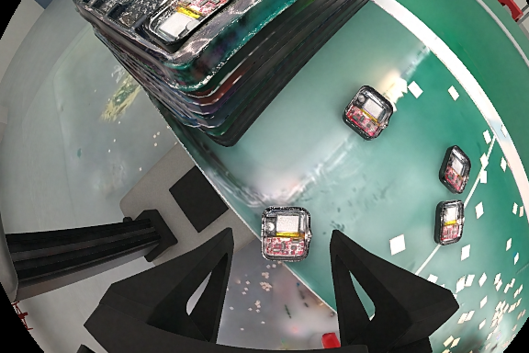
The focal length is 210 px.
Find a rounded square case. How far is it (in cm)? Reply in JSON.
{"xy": [278, 230], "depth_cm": 15.7}
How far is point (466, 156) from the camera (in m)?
0.152
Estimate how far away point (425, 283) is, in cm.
4.3
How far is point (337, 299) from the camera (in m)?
0.085
